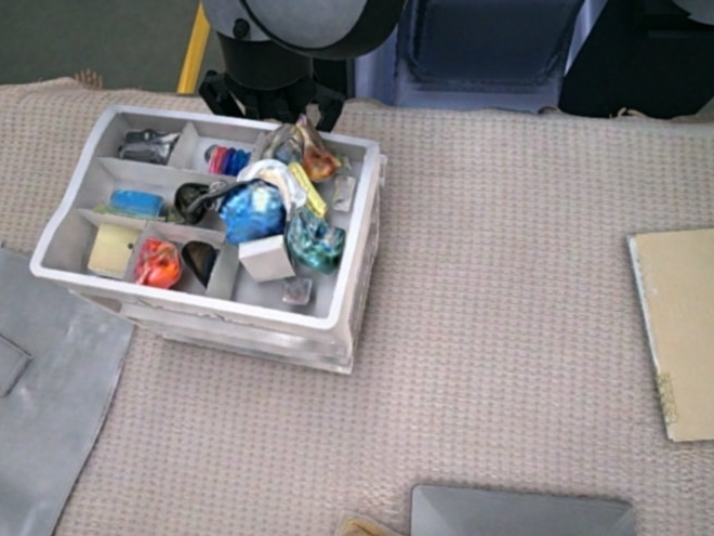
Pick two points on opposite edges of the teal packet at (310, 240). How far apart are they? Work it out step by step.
Physical span ≈ 4.2 cm
Endpoints: (288, 227), (340, 257)
Span in the image = √((340 − 288)² + (257 − 227)²) = 60 px
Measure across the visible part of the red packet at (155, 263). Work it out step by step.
Physical span ≈ 3.1 cm
Endpoints: (137, 258), (181, 271)
Span in the image = √((181 − 137)² + (271 − 258)²) = 46 px
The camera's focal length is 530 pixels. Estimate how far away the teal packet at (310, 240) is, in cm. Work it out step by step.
Distance from the camera = focal length × physical span ÷ span in the image = 530 × 4.2 ÷ 60 = 37.1 cm
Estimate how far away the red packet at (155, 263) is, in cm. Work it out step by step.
Distance from the camera = focal length × physical span ÷ span in the image = 530 × 3.1 ÷ 46 = 35.7 cm
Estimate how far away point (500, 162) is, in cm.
60.1
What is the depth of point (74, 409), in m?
0.57
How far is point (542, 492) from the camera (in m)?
0.52
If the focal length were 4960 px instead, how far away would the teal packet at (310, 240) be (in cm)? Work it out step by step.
Distance from the camera = focal length × physical span ÷ span in the image = 4960 × 4.2 ÷ 60 = 347.2 cm
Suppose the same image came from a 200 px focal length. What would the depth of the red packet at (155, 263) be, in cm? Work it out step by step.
Distance from the camera = focal length × physical span ÷ span in the image = 200 × 3.1 ÷ 46 = 13.5 cm
